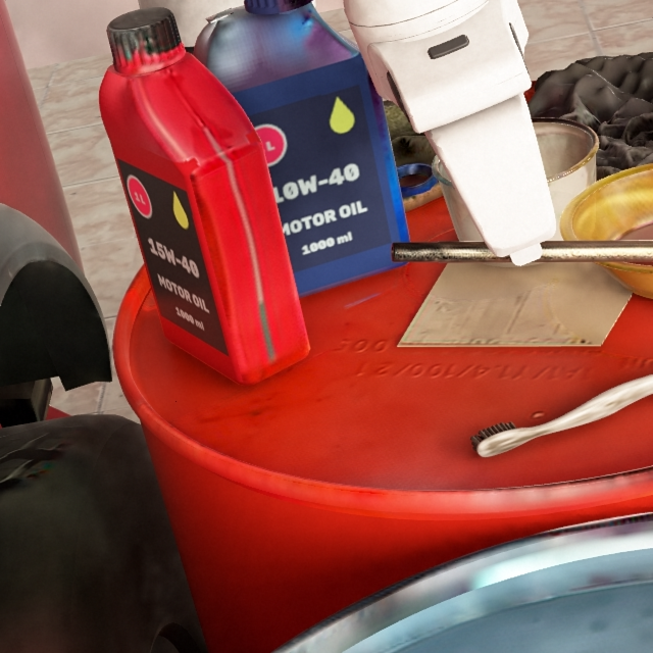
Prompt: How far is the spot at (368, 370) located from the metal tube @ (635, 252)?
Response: 7.2 inches

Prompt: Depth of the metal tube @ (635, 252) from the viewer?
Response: 39.9 inches

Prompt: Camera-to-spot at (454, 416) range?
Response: 40.2 inches

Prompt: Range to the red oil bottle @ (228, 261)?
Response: 41.5 inches

